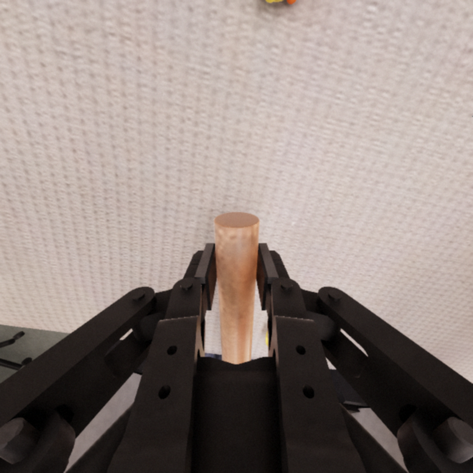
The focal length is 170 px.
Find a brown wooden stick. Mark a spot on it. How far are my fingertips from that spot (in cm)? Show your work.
Where the fingertips would meet: at (236, 261), depth ≈ 11.4 cm
Brown wooden stick: at (238, 241), depth ≈ 9.1 cm
Forward = object depth - fingertip depth = 9.1 - 11.4 = -2.3 cm
Right of the fingertips ≈ 0.1 cm
Down from the fingertips ≈ -1.3 cm
Straight-line distance = sqrt(forward^2 + right^2 + down^2) = sqrt((-2.3)^2 + 0.1^2 + (-1.3)^2) = 2.6 cm
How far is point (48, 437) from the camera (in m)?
0.041
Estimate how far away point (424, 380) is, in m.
0.044
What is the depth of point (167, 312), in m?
0.063
